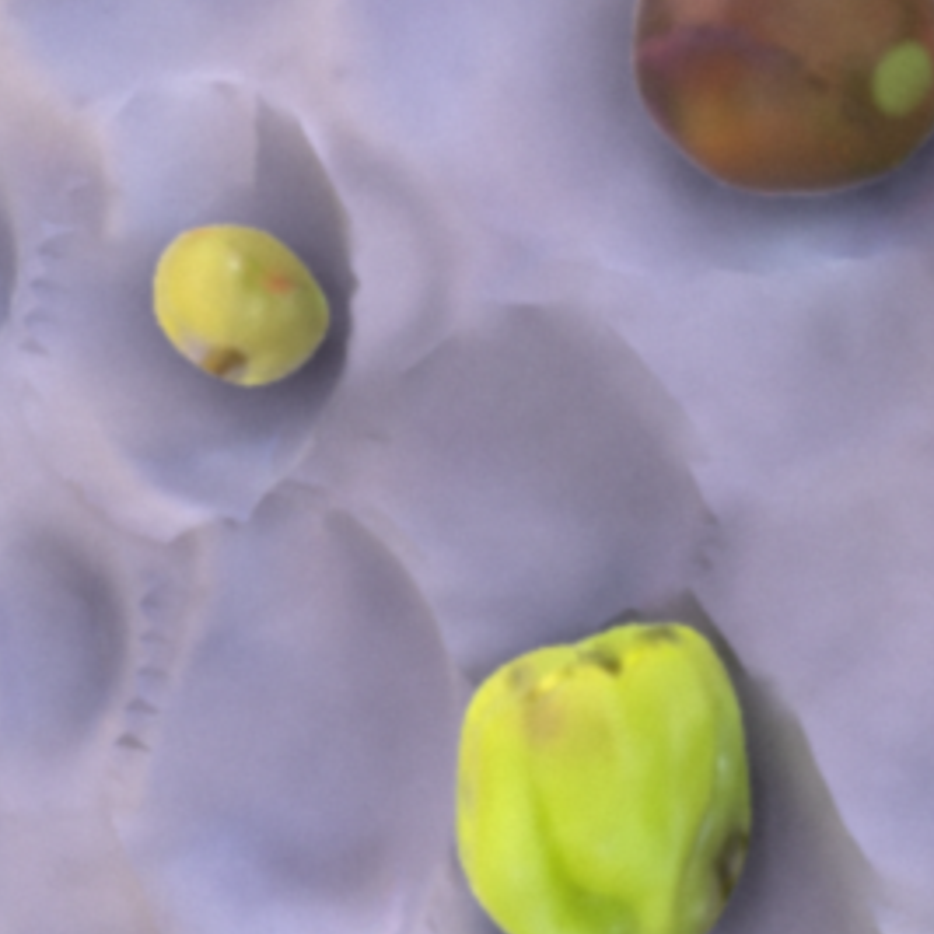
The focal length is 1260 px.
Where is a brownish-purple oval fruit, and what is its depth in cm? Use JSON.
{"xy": [816, 40], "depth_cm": 16.4}
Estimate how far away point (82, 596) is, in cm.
24.7
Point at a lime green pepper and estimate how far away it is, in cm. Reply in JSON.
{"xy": [578, 841], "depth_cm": 17.5}
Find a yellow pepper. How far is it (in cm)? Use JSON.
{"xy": [260, 323], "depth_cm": 22.9}
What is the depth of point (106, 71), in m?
0.237
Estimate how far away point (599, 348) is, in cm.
19.9
